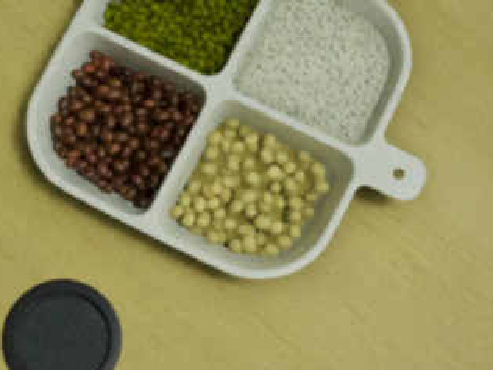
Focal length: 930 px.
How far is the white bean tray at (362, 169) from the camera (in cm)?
45.5
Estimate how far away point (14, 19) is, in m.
0.495
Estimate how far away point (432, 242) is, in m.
0.465
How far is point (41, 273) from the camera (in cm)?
46.7
